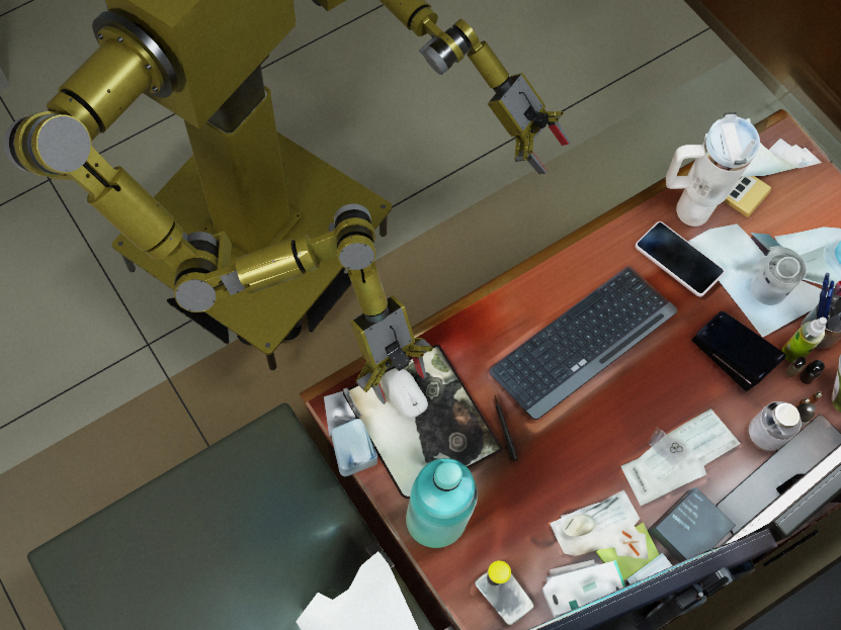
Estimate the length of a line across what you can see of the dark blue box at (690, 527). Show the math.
True size ≈ 11.5 cm
Edges: (668, 550), (714, 504)
Apparent size = √((714 - 668)² + (550 - 504)²) = 65 px
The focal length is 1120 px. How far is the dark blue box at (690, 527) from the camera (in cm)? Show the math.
Distance from the camera = focal length × true size / apparent size = 1120 × 11.5 / 65 = 198.2 cm
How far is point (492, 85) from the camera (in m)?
2.364
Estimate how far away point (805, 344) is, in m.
2.045
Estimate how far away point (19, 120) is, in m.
1.881
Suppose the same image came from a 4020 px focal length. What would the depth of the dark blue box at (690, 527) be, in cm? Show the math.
Distance from the camera = focal length × true size / apparent size = 4020 × 11.5 / 65 = 711.2 cm
